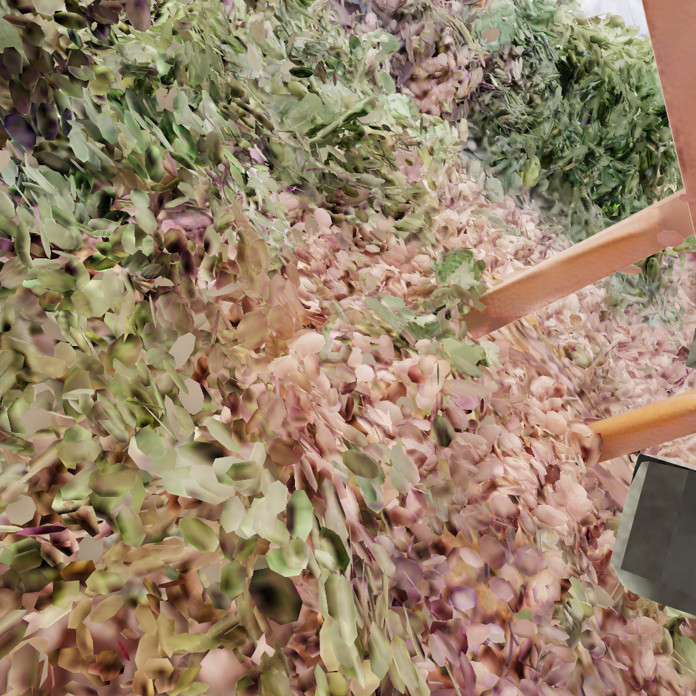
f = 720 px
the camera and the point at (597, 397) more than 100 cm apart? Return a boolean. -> false
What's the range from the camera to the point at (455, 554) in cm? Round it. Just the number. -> 38
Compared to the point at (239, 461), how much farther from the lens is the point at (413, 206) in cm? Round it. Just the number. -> 27
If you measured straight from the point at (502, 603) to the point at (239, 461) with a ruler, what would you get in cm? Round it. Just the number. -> 21
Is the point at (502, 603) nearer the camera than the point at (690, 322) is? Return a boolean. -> true
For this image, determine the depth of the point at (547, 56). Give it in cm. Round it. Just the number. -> 87
